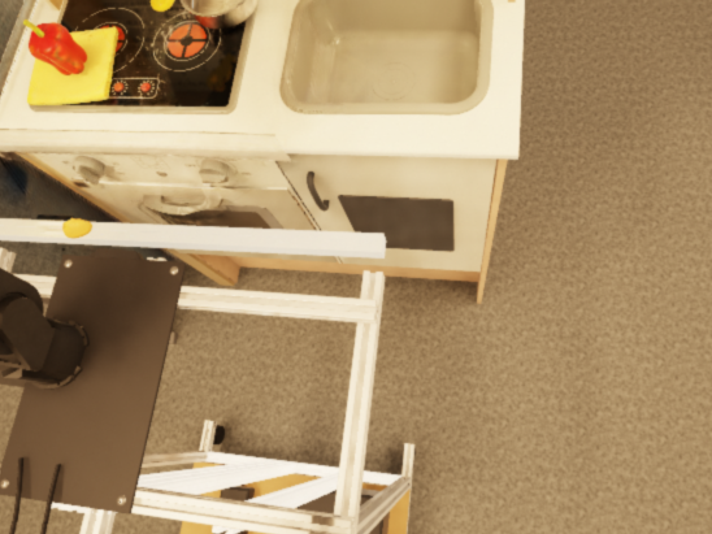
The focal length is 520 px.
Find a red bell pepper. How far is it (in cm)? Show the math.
Location: (60, 46)
Edges: (43, 62), (64, 27)
Span in the image = √((64 - 43)² + (62 - 27)²) = 41 px
Real span ≈ 4.9 cm
Distance = focal length · real span / span in the image = 520 · 4.9 / 41 = 62.1 cm
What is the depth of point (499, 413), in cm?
112.6
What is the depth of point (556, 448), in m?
1.091
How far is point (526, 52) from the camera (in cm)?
137.9
